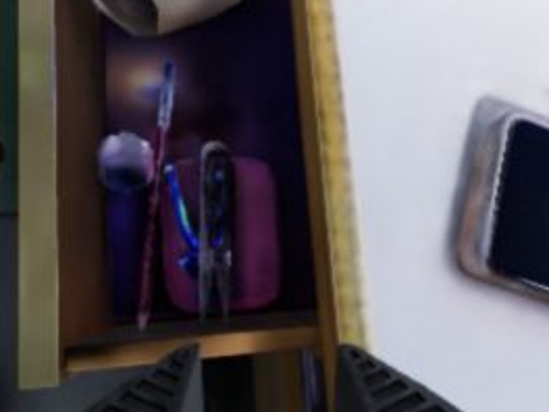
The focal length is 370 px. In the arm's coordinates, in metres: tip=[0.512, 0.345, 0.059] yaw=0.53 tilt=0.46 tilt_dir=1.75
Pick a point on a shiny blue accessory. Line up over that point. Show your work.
Shiny blue accessory: pixel (186, 267)
Spot straight below the gripper: (232, 344)
Error right in the picture: about -0.025 m
Error up in the picture: about 0.042 m
Picture right, in the arm's axes = (cos(yaw), sin(yaw)) = (cos(0.53), sin(0.53)) = (0.863, 0.506)
Picture up, in the arm's axes = (-sin(yaw), cos(yaw)) = (-0.506, 0.863)
Move = error right * picture right + error up * picture up = -0.025 * (0.863, 0.506) + 0.042 * (-0.506, 0.863) = (-0.043, 0.024) m
New position = tip + move = (0.512, 0.345) + (-0.043, 0.024) = (0.469, 0.369) m
Distance to move = sqrt((-0.043)^2 + 0.024^2) = 0.049 m
Lined up before the move (within 0.02 m)? 0.049 >= 0.02, so no
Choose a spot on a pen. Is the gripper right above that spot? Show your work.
Pen: pixel (144, 275)
Spot straight below the gripper: (232, 344)
Error right in the picture: about -0.054 m
Error up in the picture: about 0.039 m
Picture right, in the arm's axes = (cos(yaw), sin(yaw)) = (cos(0.53), sin(0.53)) = (0.863, 0.506)
Picture up, in the arm's axes = (-sin(yaw), cos(yaw)) = (-0.506, 0.863)
Move = error right * picture right + error up * picture up = -0.054 * (0.863, 0.506) + 0.039 * (-0.506, 0.863) = (-0.066, 0.006) m
New position = tip + move = (0.512, 0.345) + (-0.066, 0.006) = (0.446, 0.351) m
Distance to move = sqrt((-0.066)^2 + 0.006^2) = 0.066 m
Lined up (within 0.02 m)? 0.066 >= 0.02, so no
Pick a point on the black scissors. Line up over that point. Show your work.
Black scissors: pixel (204, 292)
Spot straight below the gripper: (232, 344)
Error right in the picture: about -0.014 m
Error up in the picture: about 0.027 m
Picture right, in the arm's axes = (cos(yaw), sin(yaw)) = (cos(0.53), sin(0.53)) = (0.863, 0.506)
Picture up, in the arm's axes = (-sin(yaw), cos(yaw)) = (-0.506, 0.863)
Move = error right * picture right + error up * picture up = -0.014 * (0.863, 0.506) + 0.027 * (-0.506, 0.863) = (-0.026, 0.016) m
New position = tip + move = (0.512, 0.345) + (-0.026, 0.016) = (0.486, 0.361) m
Distance to move = sqrt((-0.026)^2 + 0.016^2) = 0.031 m
Lined up before the move (within 0.02 m)? 0.031 >= 0.02, so no
